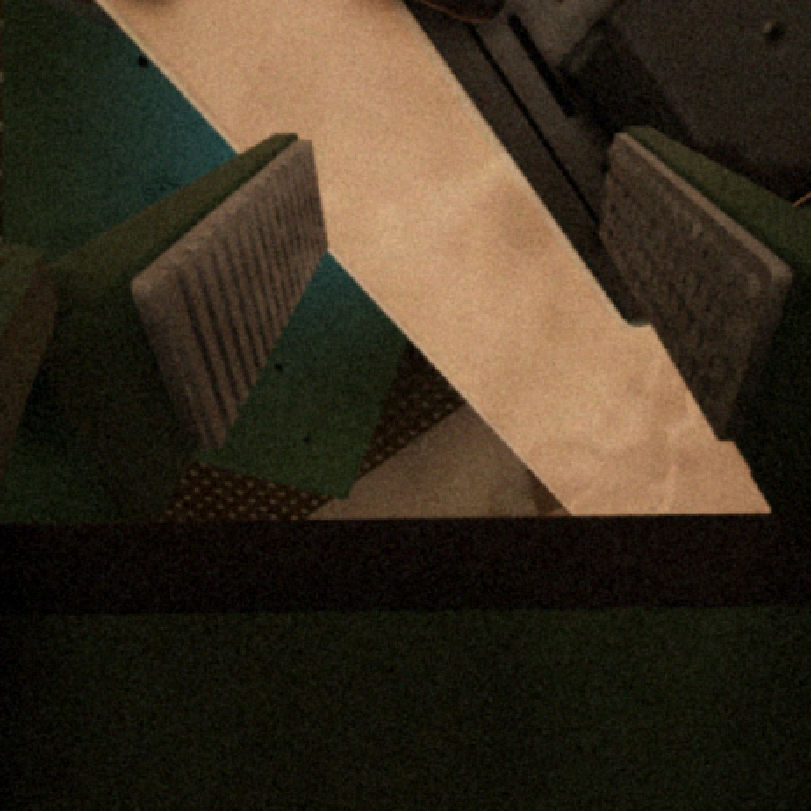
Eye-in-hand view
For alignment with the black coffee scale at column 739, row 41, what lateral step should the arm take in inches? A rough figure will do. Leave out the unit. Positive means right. +4
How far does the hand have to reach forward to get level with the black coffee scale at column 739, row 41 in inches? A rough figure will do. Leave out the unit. 4
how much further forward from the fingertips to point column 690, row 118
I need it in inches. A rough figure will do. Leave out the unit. 4
